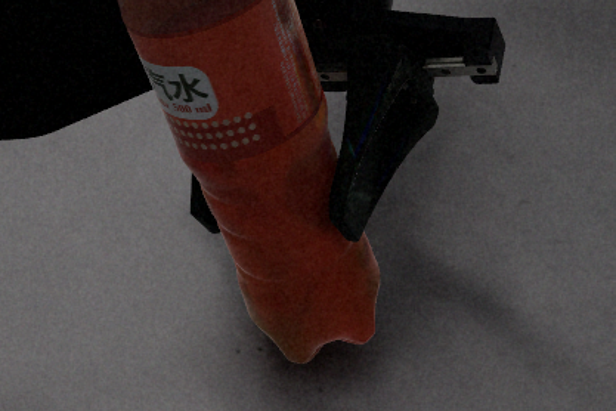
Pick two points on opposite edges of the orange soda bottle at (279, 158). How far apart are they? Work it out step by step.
Actual span ≈ 5.5 cm
Edges: (201, 185), (332, 141)
Span in the image = sqrt((332 - 201)^2 + (185 - 141)^2) = 138 px
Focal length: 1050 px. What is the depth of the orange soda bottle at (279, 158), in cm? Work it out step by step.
Depth = focal length * actual span / span in the image = 1050 * 5.5 / 138 = 41.8 cm
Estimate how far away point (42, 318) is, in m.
0.506
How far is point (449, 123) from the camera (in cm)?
59.1
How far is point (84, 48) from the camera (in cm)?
110.2
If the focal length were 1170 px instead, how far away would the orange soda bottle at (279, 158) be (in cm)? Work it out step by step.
Depth = focal length * actual span / span in the image = 1170 * 5.5 / 138 = 46.6 cm
